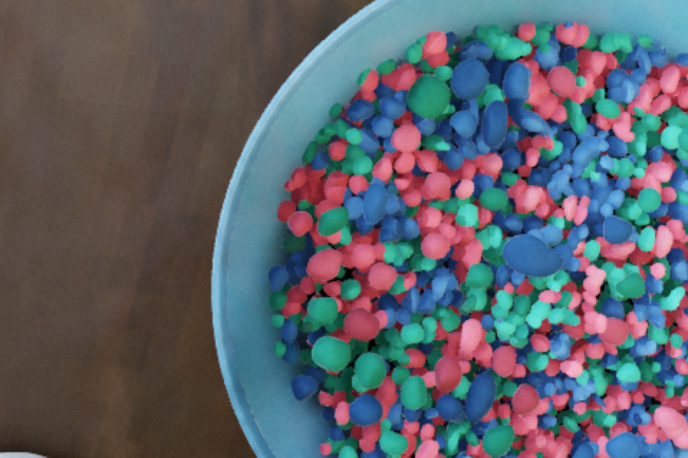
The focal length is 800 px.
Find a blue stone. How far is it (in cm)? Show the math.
Position in the image: (496, 121)
Edges: (494, 100), (494, 147)
Apparent span = 147 − 100 = 47 px
True span ≈ 1.3 cm
Distance = focal length × true span ÷ apparent span = 800 × 1.3 ÷ 47 = 22.1 cm
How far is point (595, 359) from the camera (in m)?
0.242
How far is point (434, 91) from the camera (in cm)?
21.5
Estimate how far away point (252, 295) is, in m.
0.214
